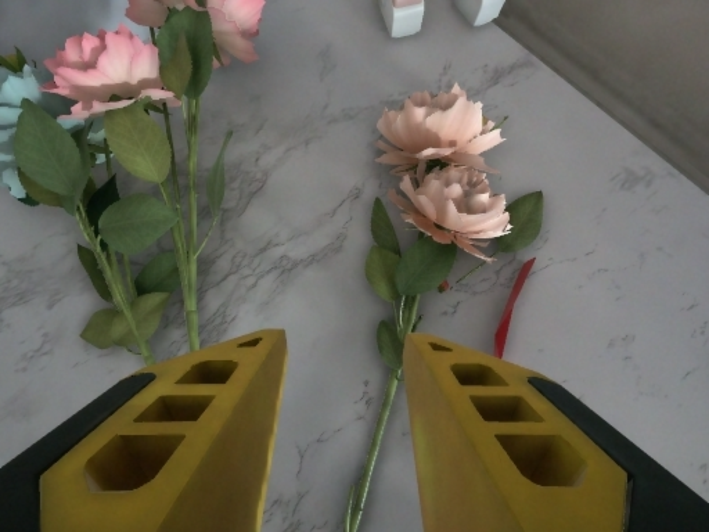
<question>The pink flowers at 195,45 or the peach flower stem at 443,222: which one is nearer the fingertips?</question>
<answer>the peach flower stem</answer>
<question>Left or right of the gripper: the light blue flower at 71,147?</question>
<answer>left</answer>
<question>Horizontal alignment with the red ribbon requires moving which way, left or right?</question>
<answer>right</answer>
<question>how far ahead of the gripper tips is the light blue flower at 71,147 along its axis
In meters, please.</question>
<answer>0.118 m</answer>
<question>For this frame, decide whether the end effector is aligned with pixel 475,283 to within 0.04 m.</question>
<answer>no</answer>
<question>How far away along the pointing direction is the red ribbon from the gripper fingertips, in meters?</question>
<answer>0.096 m</answer>
